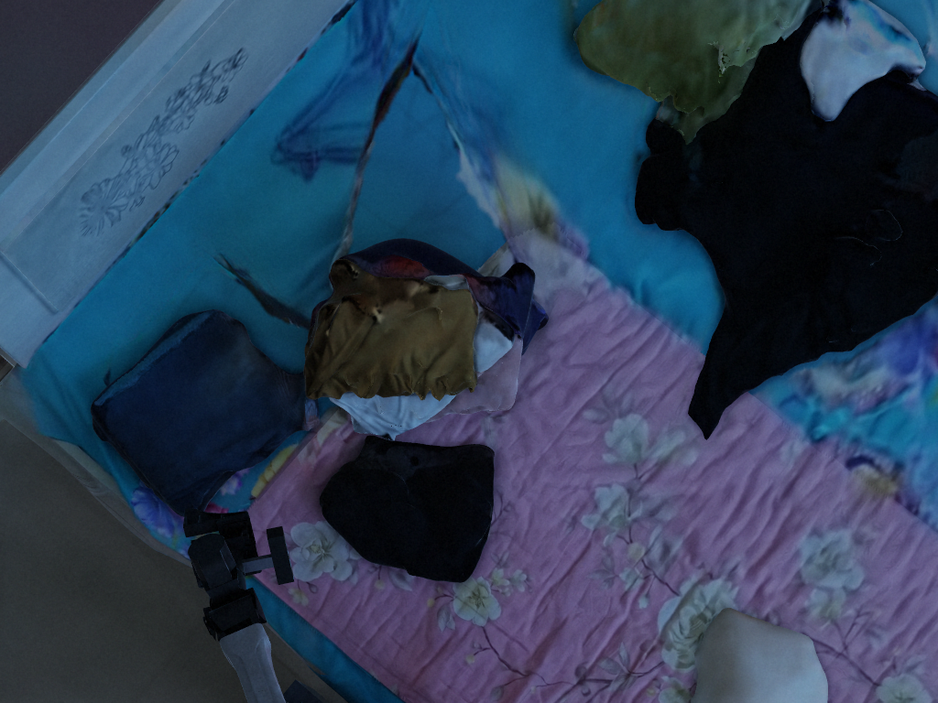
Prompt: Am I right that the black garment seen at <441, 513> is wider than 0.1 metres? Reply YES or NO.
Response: YES

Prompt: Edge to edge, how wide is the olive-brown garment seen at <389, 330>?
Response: about 0.19 metres

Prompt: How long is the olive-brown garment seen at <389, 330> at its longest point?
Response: about 0.27 metres

